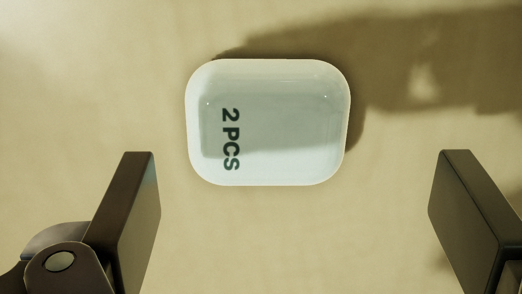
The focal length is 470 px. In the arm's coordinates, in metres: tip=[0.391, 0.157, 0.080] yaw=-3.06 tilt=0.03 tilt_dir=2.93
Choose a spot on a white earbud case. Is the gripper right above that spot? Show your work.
White earbud case: pixel (242, 123)
Going straight down, the gripper lands at: (288, 136)
Gap right in the picture ~ -0.015 m
Gap up in the picture ~ 0.005 m
Picture right, in the arm's axes = (cos(yaw), sin(yaw)) = (cos(-3.06), sin(-3.06)) = (-0.997, -0.082)
Picture up, in the arm's axes = (-sin(yaw), cos(yaw)) = (0.082, -0.997)
Move = gap right * picture right + gap up * picture up = -0.015 * (-0.997, -0.082) + 0.005 * (0.082, -0.997) = (0.015, -0.004) m
New position = tip + move = (0.391, 0.157) + (0.015, -0.004) = (0.406, 0.153) m
Distance to move = sqrt(0.015**2 + (-0.004)**2) = 0.016 m
Lined up (within 0.02 m)? 0.016 < 0.02, so yes
